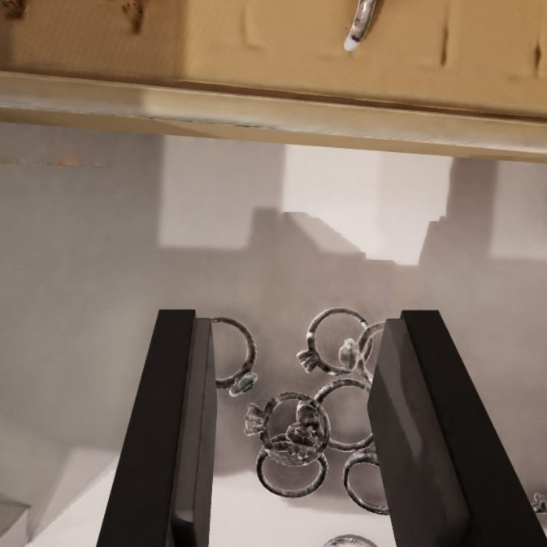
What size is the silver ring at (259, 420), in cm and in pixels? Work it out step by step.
Real span ~ 2.0 cm
Edges: (266, 404), (321, 454)
Span in the image = sqrt((321 - 266)**2 + (454 - 404)**2) = 74 px
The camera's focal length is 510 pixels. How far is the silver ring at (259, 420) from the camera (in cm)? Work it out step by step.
Depth = focal length * real span / span in the image = 510 * 2.0 / 74 = 13.8 cm
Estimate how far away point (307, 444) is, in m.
0.142
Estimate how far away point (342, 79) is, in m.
0.097
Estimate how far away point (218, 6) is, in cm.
9.3
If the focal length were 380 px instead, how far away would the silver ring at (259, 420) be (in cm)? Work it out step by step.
Depth = focal length * real span / span in the image = 380 * 2.0 / 74 = 10.3 cm
